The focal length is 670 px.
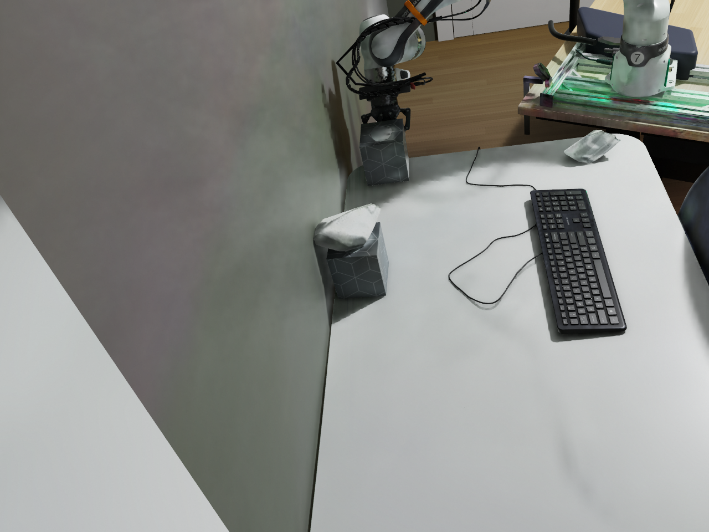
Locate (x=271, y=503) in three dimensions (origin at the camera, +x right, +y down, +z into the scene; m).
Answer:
(-0.123, 0.353, 1.001)

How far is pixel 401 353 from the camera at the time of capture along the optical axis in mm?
1421

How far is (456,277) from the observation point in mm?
1552

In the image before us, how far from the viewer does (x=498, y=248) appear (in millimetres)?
1595

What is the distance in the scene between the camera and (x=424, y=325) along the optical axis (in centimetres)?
146.4

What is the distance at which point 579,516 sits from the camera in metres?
1.107

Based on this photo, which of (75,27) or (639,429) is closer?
(75,27)

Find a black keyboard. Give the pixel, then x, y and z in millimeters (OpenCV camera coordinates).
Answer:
(570,262), at (480, -7, 1493)

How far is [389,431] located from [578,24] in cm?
159.1

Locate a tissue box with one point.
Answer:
(391, 142)

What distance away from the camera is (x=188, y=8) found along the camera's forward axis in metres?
0.855

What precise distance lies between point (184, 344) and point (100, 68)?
0.302m

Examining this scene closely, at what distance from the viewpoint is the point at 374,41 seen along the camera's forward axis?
5.556 feet

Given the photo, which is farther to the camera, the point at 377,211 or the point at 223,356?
the point at 377,211

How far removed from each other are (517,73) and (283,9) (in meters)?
2.455

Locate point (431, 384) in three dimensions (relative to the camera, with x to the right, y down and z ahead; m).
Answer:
(0.154, 0.237, 1.350)

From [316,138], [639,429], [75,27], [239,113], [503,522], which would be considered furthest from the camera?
[316,138]

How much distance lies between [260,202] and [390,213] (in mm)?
722

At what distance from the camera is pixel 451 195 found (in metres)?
1.771
